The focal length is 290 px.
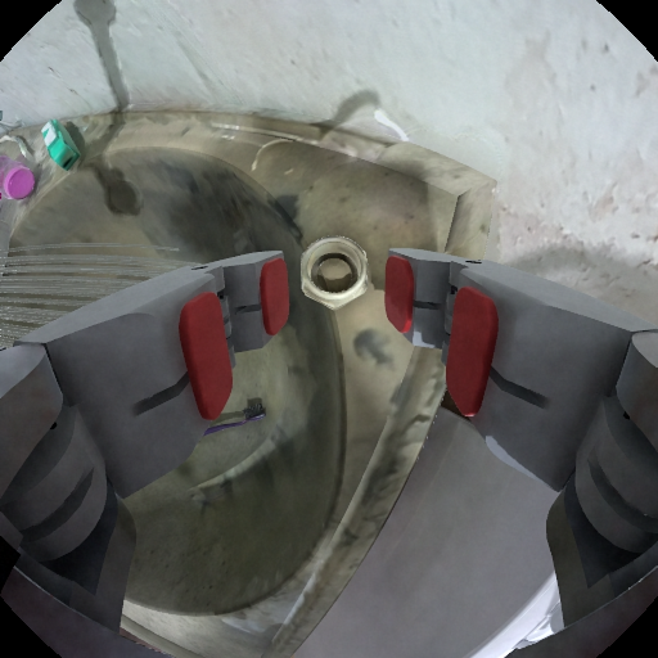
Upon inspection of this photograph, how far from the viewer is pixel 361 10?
0.263ft

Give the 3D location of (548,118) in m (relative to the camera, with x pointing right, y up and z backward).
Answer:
(0.121, 0.116, -0.098)

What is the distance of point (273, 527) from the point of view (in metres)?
0.26

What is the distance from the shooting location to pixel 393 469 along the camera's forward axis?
0.16m

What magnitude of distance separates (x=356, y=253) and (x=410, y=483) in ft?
1.67

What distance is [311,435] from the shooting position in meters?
0.27

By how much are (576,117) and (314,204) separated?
177 mm

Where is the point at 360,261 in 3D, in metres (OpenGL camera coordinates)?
(0.018, 0.038, -0.163)

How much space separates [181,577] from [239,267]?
1.201 ft

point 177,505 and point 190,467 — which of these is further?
point 190,467

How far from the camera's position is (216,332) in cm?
7.1

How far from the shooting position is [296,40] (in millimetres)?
109

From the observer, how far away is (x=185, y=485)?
363mm

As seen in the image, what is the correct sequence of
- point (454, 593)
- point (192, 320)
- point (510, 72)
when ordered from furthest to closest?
point (454, 593)
point (510, 72)
point (192, 320)

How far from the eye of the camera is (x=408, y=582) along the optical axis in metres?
0.30

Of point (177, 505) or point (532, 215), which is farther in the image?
point (177, 505)

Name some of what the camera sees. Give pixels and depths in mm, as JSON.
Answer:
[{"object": "cream plastic ring", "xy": [324, 248], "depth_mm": 172}, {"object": "purple toothbrush", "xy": [256, 409], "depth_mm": 371}]

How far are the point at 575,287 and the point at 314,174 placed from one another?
1.012 feet
